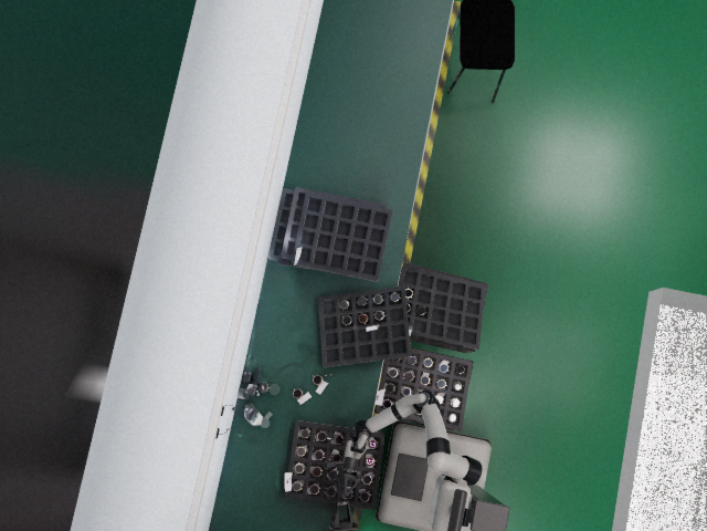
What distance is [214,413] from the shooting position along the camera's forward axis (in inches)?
119.12

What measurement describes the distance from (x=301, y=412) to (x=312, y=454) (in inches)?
7.08

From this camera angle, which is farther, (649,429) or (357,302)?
(357,302)

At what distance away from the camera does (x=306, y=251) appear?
3.626 meters

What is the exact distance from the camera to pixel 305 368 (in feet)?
12.054

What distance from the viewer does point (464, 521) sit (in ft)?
9.874

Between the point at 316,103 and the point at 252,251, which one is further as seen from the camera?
the point at 316,103

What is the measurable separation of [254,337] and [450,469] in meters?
1.039

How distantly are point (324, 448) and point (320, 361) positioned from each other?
361 mm

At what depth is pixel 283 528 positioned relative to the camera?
358.4 centimetres

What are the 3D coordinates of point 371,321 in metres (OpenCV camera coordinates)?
(0.077, 0.235, 3.667)

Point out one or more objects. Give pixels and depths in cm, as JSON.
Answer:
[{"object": "compartment tray", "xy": [356, 246], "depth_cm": 363.0}, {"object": "dark grey tray", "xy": [334, 331], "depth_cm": 366.0}]

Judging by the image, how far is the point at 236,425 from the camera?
364.0cm

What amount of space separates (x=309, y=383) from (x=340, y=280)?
454 millimetres

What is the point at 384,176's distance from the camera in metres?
3.790

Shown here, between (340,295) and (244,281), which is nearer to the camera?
(244,281)

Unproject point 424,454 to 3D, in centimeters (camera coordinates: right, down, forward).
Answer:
(34.1, 90.2, 417.8)

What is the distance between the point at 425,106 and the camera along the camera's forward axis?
383.5cm
